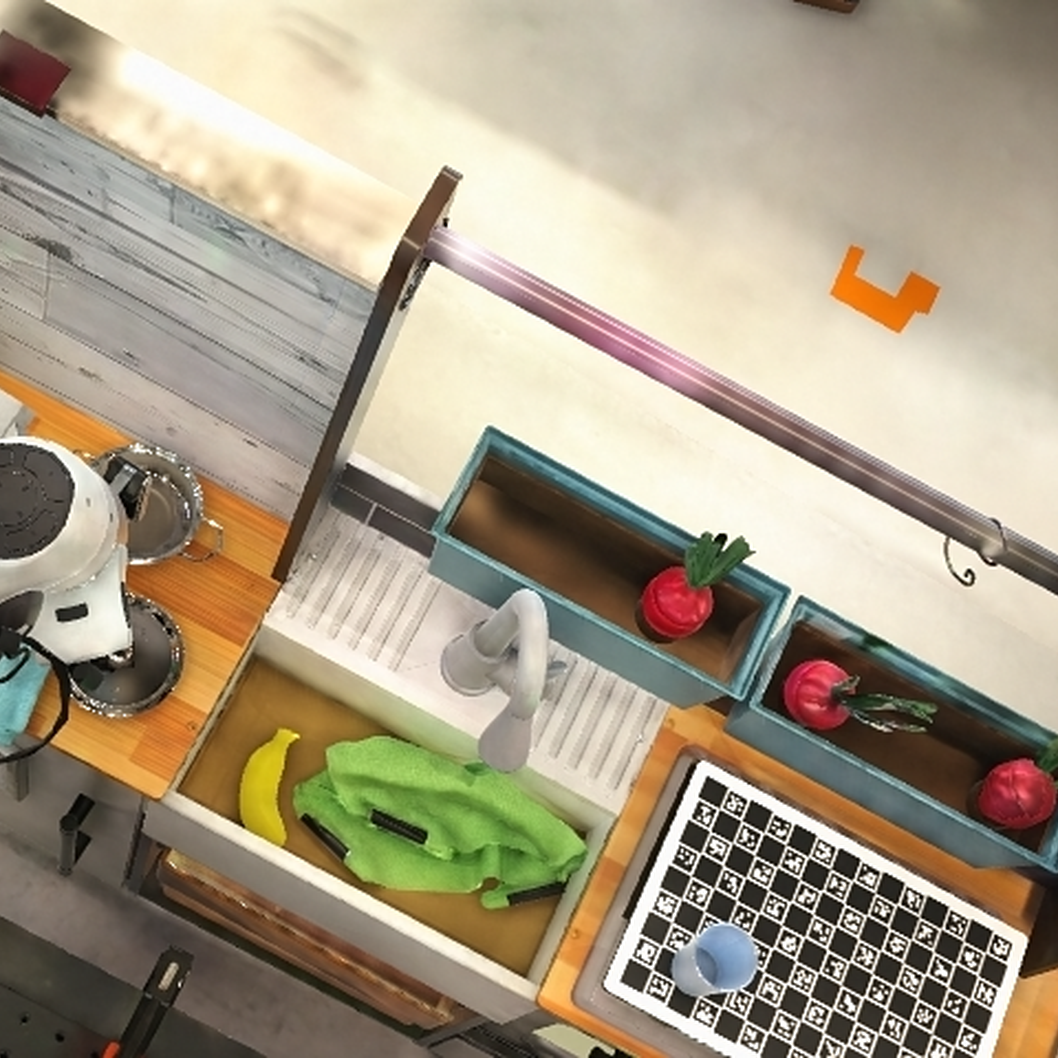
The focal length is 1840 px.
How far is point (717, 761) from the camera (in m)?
1.488
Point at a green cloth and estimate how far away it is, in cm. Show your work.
Position in the image: (406, 807)
Endpoints: (295, 788), (583, 863)
Span in pixels = sqrt((583 - 295)^2 + (863 - 788)^2) = 298 px
Real span: about 24.4 cm
Distance from the camera = focal length * real span / span in pixels = 1840 * 24.4 / 298 = 150.7 cm
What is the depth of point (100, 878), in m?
1.862
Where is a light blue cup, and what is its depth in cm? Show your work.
Position in the image: (728, 944)
Endpoints: (715, 924), (715, 994)
Span in pixels = 994 - 924 = 70 px
Real span: about 5.2 cm
Distance from the camera = focal length * real span / span in pixels = 1840 * 5.2 / 70 = 136.7 cm
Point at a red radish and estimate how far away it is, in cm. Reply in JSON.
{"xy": [1026, 799], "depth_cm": 136.3}
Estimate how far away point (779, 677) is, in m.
1.418
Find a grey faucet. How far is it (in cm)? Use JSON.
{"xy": [530, 618], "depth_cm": 127.3}
